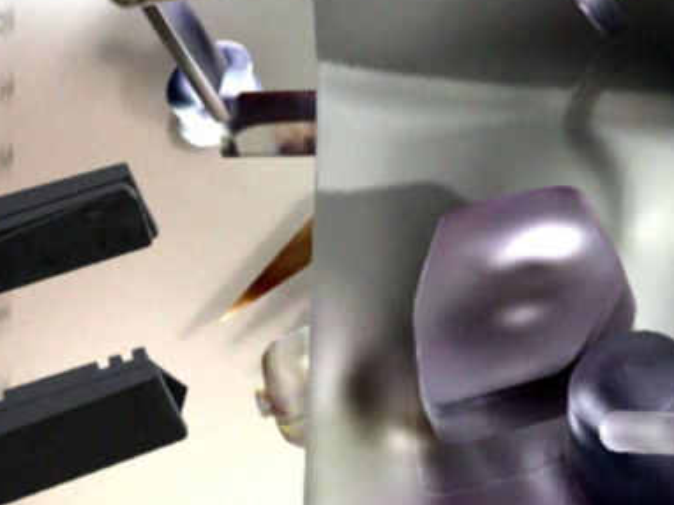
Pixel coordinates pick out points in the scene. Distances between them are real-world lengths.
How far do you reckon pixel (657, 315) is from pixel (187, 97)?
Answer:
41.7 centimeters
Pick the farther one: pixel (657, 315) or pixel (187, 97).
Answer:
pixel (187, 97)
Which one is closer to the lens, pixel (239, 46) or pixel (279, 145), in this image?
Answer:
pixel (279, 145)
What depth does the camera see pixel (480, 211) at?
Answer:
35.1 centimeters
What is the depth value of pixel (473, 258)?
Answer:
34.6 centimeters
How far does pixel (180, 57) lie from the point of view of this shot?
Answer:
48.3 centimeters
